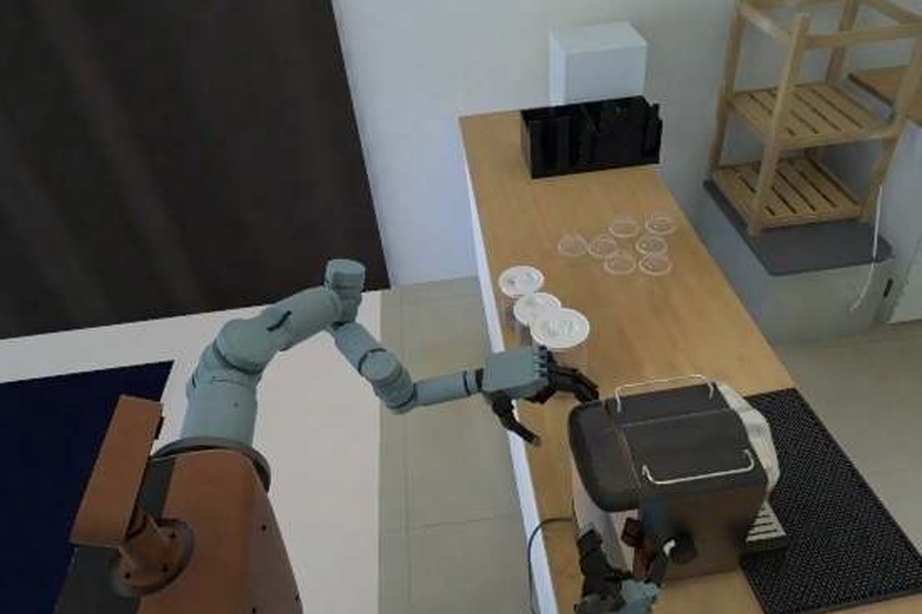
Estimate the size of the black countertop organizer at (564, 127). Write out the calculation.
Actual size ≈ 46.7 cm
Edge pixels: (520, 145), (662, 127)
Size in pixels = sqrt((662 - 520)^2 + (145 - 127)^2) = 143 px
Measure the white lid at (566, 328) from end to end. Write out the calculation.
Actual size ≈ 12.2 cm
Edge pixels: (530, 328), (589, 328)
Size in pixels = 589 - 530 = 59 px
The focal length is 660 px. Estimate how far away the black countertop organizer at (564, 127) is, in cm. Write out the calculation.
Depth = focal length * actual size / size in pixels = 660 * 46.7 / 143 = 215.5 cm
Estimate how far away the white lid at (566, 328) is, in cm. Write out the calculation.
Depth = focal length * actual size / size in pixels = 660 * 12.2 / 59 = 136.5 cm
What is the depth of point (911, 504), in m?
2.058
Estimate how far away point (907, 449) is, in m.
2.212
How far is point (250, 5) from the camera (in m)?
2.300
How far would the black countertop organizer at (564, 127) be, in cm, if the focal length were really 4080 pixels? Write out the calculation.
Depth = focal length * actual size / size in pixels = 4080 * 46.7 / 143 = 1332.4 cm
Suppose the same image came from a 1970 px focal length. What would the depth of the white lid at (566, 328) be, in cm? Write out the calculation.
Depth = focal length * actual size / size in pixels = 1970 * 12.2 / 59 = 407.4 cm
